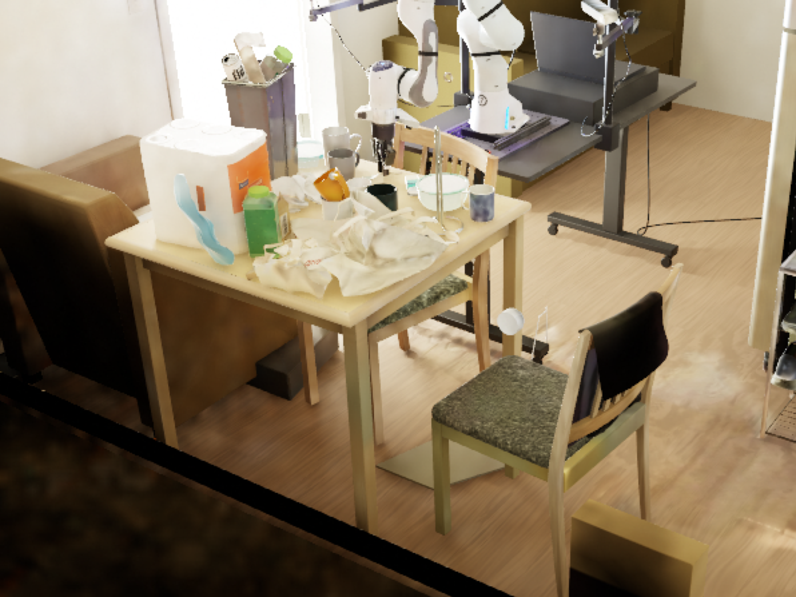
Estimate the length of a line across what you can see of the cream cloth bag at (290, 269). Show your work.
Physical size ≈ 13.8 cm
Edges: (285, 289), (299, 239)
Size in pixels = √((299 − 285)² + (289 − 239)²) = 52 px
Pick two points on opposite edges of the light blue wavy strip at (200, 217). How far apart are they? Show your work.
Physical size ≈ 27.5 cm
Edges: (179, 173), (222, 265)
Size in pixels = √((222 − 179)² + (265 − 173)²) = 102 px
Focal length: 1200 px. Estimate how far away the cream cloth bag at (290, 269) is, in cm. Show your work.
Depth = focal length × physical size / size in pixels = 1200 × 13.8 / 52 = 318.5 cm
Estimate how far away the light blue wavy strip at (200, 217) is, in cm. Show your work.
Depth = focal length × physical size / size in pixels = 1200 × 27.5 / 102 = 323.5 cm
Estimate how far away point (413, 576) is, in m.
3.388
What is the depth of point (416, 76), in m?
3.698
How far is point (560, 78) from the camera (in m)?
4.451
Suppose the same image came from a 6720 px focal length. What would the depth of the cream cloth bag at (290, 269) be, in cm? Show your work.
Depth = focal length × physical size / size in pixels = 6720 × 13.8 / 52 = 1783.4 cm
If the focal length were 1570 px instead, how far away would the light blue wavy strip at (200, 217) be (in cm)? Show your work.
Depth = focal length × physical size / size in pixels = 1570 × 27.5 / 102 = 423.3 cm
